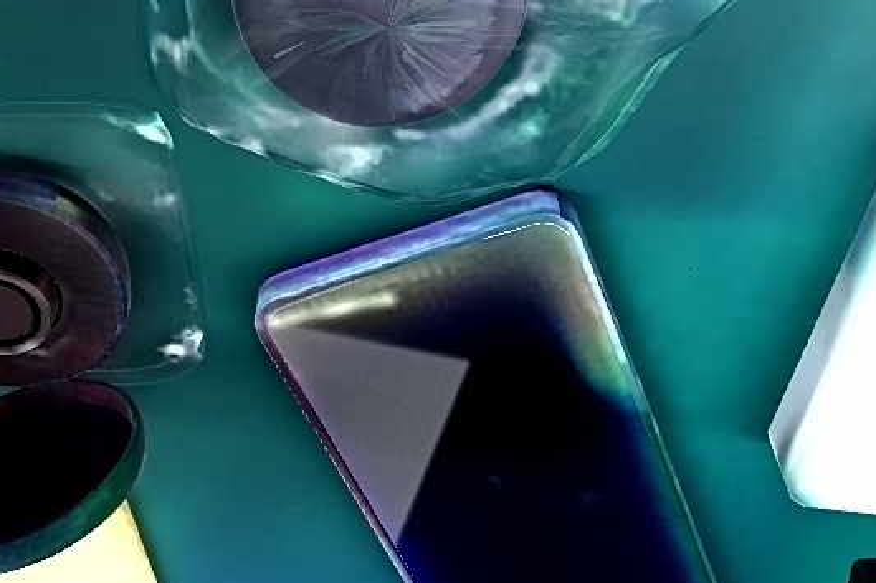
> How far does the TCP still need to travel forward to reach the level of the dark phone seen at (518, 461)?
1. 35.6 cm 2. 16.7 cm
2
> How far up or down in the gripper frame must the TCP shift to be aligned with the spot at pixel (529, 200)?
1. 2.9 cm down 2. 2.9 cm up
1
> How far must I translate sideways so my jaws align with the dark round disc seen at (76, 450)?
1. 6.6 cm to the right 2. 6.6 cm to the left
2
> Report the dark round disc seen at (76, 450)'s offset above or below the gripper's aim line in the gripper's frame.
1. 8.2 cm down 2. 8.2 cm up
1
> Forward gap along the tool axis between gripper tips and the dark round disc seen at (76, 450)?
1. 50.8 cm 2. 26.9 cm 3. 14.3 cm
3
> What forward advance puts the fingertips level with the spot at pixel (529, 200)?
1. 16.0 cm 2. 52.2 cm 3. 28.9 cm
1
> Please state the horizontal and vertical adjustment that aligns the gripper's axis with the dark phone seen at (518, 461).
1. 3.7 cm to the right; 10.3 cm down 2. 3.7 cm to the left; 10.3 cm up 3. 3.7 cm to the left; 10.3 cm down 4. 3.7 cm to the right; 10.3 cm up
1
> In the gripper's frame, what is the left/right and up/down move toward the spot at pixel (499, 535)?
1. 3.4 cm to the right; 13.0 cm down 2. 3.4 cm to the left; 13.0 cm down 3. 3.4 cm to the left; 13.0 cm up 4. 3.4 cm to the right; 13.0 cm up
1
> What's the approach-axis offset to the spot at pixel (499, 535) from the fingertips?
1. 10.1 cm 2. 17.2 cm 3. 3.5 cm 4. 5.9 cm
2
